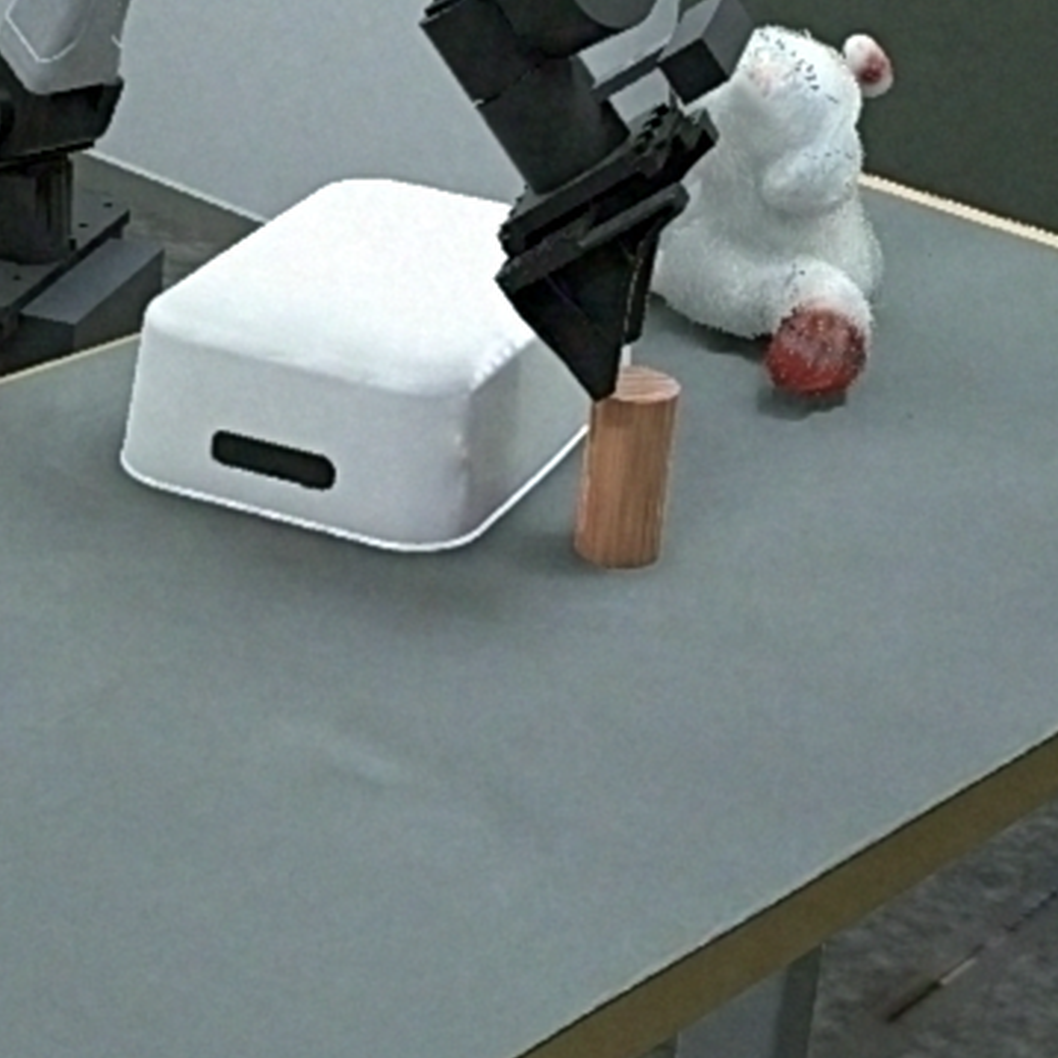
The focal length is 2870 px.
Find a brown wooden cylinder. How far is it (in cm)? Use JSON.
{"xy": [620, 452], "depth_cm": 145.7}
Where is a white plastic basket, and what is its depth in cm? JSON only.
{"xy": [428, 408], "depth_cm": 147.1}
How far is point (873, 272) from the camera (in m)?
1.76
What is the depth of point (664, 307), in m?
1.80
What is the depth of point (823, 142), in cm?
170.2
